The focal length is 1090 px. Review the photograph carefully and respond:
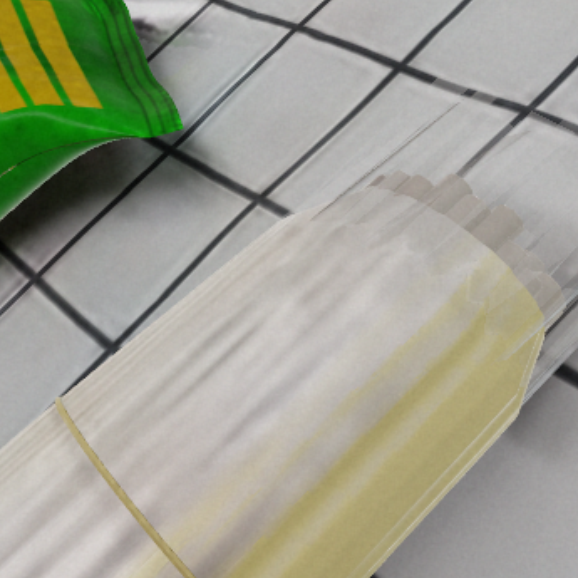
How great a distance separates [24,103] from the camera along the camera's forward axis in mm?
244

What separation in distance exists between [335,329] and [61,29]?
0.151 metres

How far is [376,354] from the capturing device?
0.160 m

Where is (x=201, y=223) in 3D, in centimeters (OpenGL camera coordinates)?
(-2.0, 1.5, -25.2)

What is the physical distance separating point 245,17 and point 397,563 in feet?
0.558

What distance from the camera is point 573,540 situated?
174 millimetres

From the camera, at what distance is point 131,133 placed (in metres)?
0.239

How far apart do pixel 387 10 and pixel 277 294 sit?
0.131 m

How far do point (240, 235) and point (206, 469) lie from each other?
97 millimetres

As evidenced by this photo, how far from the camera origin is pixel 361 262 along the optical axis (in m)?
0.167

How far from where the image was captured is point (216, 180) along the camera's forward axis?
260mm

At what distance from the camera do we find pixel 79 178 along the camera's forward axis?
0.929ft

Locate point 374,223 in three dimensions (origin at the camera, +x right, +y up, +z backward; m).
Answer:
(0.013, 0.010, -0.173)

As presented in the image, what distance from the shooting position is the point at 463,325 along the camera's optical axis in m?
0.162

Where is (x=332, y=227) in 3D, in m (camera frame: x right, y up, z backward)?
(0.007, 0.010, -0.174)

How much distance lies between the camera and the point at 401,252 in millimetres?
167
